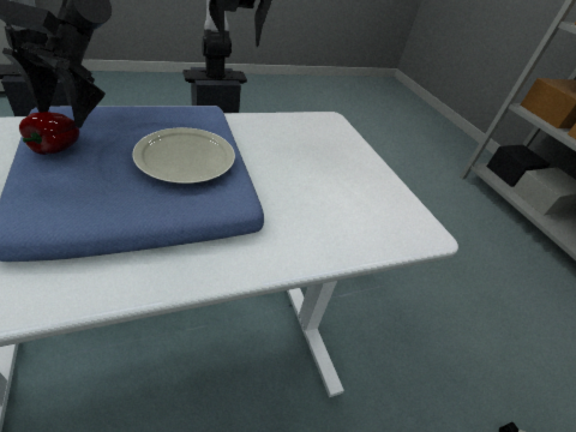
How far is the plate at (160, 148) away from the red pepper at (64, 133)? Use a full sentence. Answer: A string stretched from the plate at (160, 148) to the red pepper at (64, 133) would measure 166 mm.
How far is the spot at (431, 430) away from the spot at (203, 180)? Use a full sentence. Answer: A string stretched from the spot at (431, 430) to the spot at (203, 180) would measure 1106 mm.
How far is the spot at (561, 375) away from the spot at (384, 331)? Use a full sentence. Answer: A string stretched from the spot at (561, 375) to the spot at (384, 331) would measure 699 mm.
